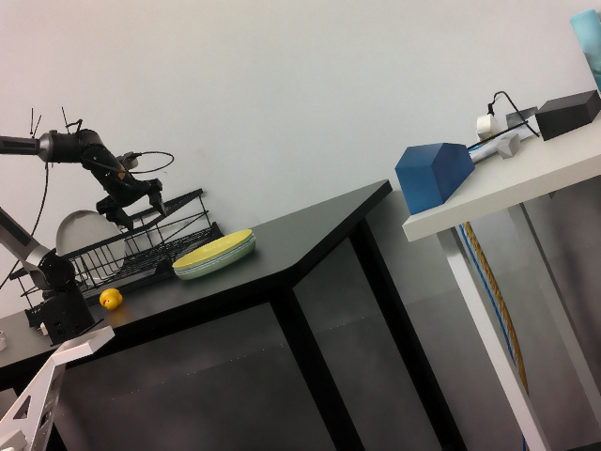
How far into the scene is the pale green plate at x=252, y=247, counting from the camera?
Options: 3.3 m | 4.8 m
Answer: 3.3 m
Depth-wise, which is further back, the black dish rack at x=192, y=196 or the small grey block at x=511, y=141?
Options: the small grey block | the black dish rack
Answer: the black dish rack
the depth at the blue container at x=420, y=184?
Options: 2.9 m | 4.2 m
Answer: 2.9 m
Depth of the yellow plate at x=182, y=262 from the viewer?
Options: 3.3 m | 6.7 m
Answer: 3.3 m
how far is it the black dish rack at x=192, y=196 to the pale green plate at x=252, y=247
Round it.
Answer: 0.4 m.
